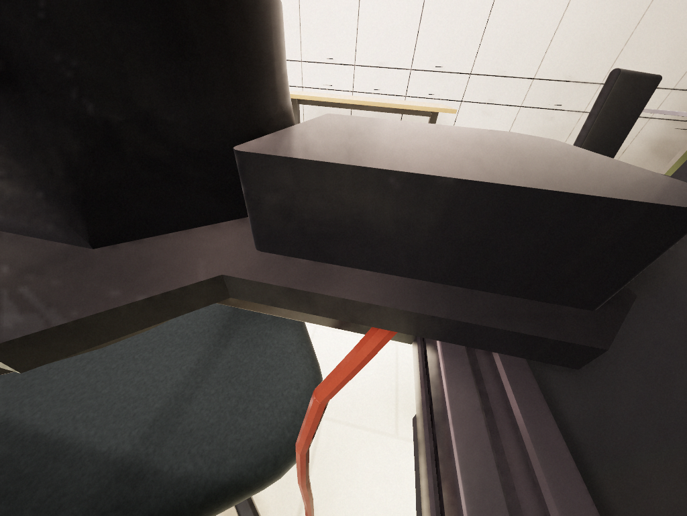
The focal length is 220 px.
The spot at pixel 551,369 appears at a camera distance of 0.074 m.
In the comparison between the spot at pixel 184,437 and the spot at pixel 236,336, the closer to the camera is the spot at pixel 184,437.
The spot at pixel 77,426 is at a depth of 0.216 m.
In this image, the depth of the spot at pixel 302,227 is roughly 0.052 m.
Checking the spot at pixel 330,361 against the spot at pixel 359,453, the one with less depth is the spot at pixel 359,453.
